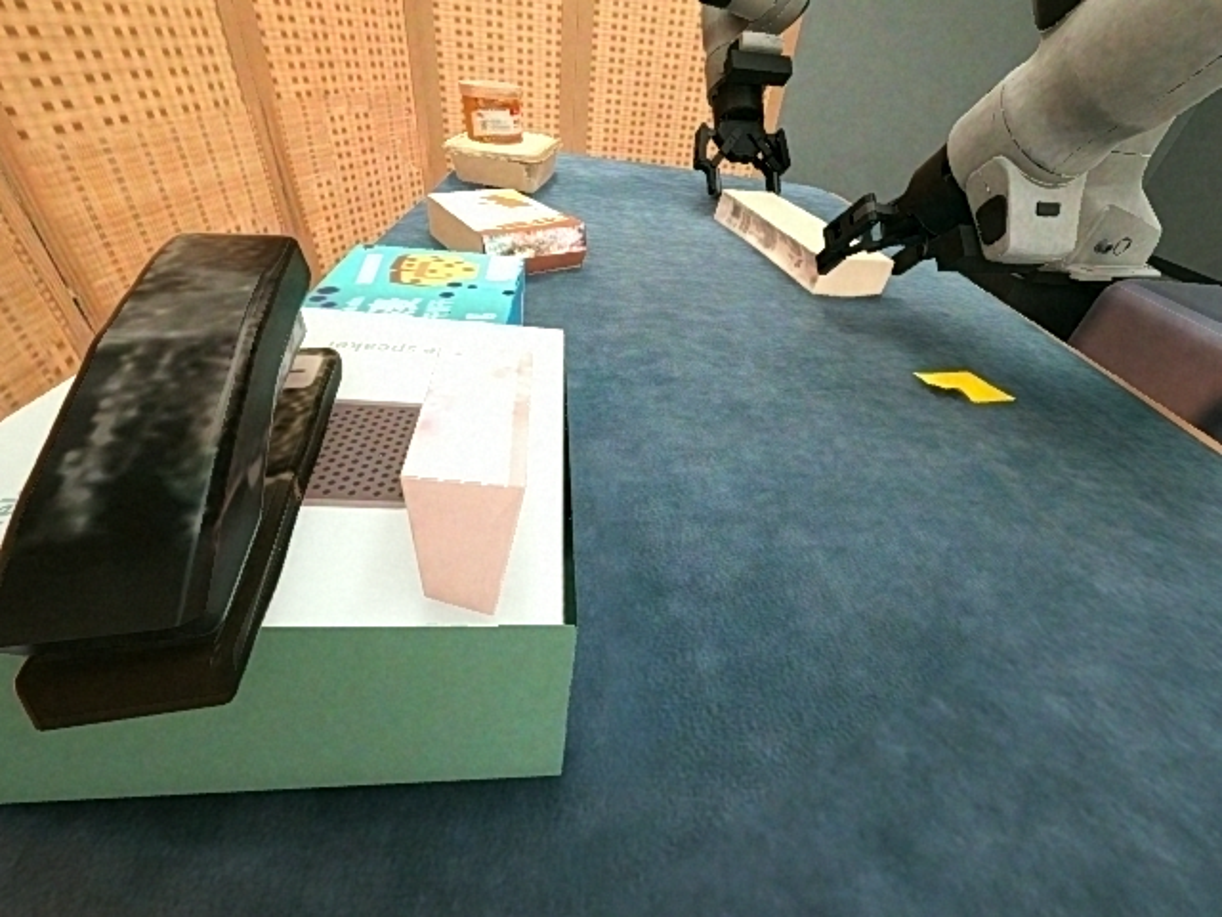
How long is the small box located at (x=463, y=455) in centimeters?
6.6 cm or so.
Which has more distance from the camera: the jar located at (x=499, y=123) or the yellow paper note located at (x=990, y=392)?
The jar, by depth.
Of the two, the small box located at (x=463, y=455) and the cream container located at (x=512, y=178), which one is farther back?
The cream container is further away.
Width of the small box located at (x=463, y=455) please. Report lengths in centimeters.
Somewhere near 2.5 cm.
